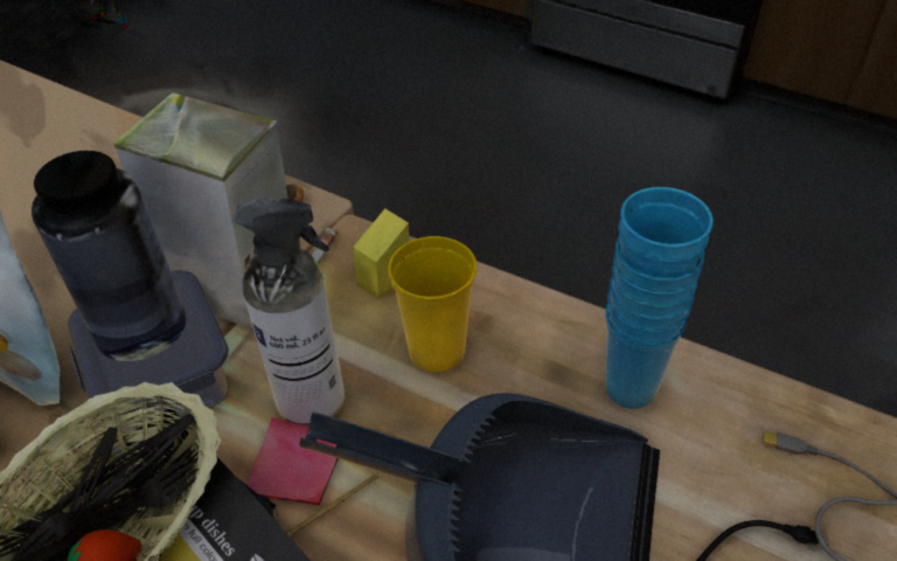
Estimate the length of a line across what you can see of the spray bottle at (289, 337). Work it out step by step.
Physical span ~ 6.8 cm
Edges: (258, 344), (332, 329)
Span in the image = sqrt((332 - 258)**2 + (344 - 329)**2) = 76 px
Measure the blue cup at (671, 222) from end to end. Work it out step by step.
Physical span ~ 7.5 cm
Edges: (621, 222), (713, 222)
Span in the image = 713 - 621 = 92 px
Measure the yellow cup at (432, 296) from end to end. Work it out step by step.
Physical span ~ 14.4 cm
Edges: (432, 236), (432, 371)
Span in the image = 371 - 236 = 135 px
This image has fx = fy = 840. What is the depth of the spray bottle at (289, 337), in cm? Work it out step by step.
Depth = focal length * physical span / span in the image = 840 * 6.8 / 76 = 75.2 cm
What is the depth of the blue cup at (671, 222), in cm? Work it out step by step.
Depth = focal length * physical span / span in the image = 840 * 7.5 / 92 = 68.5 cm
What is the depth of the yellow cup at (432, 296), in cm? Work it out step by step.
Depth = focal length * physical span / span in the image = 840 * 14.4 / 135 = 89.6 cm
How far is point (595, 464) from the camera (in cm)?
79.1
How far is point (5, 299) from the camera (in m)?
0.759
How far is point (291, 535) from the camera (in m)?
0.760
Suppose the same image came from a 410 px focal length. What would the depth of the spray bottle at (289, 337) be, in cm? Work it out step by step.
Depth = focal length * physical span / span in the image = 410 * 6.8 / 76 = 36.7 cm
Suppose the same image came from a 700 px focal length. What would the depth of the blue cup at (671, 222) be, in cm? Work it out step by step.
Depth = focal length * physical span / span in the image = 700 * 7.5 / 92 = 57.1 cm
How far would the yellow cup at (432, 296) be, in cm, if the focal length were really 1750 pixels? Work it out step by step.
Depth = focal length * physical span / span in the image = 1750 * 14.4 / 135 = 186.7 cm
